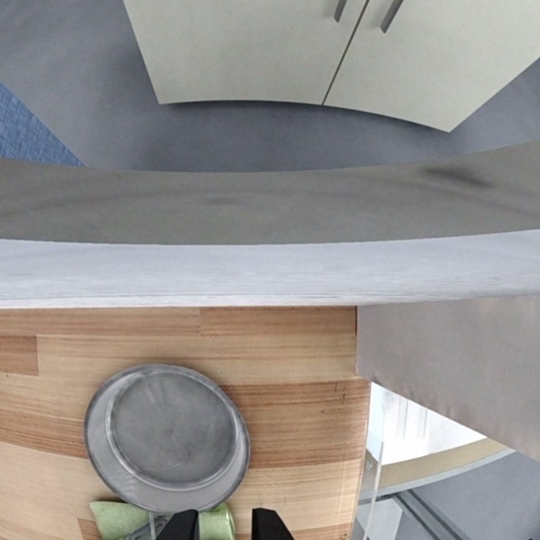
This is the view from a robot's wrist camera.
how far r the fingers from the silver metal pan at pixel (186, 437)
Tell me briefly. Distance is 2.7 inches.
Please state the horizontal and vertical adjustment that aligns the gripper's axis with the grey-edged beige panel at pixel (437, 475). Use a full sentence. The gripper should go 9.7 inches to the right and 3.7 inches down.
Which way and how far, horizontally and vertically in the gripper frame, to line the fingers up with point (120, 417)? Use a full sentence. Move the gripper 2.8 inches to the left and 1.3 inches up.
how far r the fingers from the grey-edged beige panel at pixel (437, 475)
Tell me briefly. Distance is 11.7 inches.
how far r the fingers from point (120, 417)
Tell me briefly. Distance is 3.9 inches.
